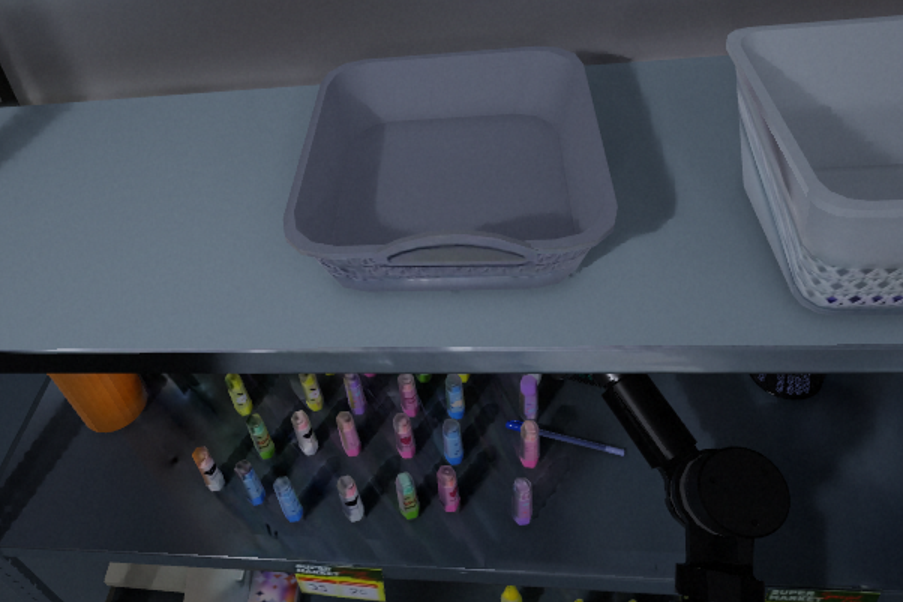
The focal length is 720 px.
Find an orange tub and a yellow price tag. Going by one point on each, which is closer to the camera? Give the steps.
Orange tub: at (101, 410), depth ≈ 92.9 cm
Yellow price tag: at (321, 583), depth ≈ 82.2 cm
Compare the depths: 82.2 < 92.9
Answer: yellow price tag
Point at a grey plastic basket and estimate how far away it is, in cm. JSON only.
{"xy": [440, 137], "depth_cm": 71.1}
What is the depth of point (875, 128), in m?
0.577
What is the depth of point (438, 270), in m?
0.536
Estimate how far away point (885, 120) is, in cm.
57.3
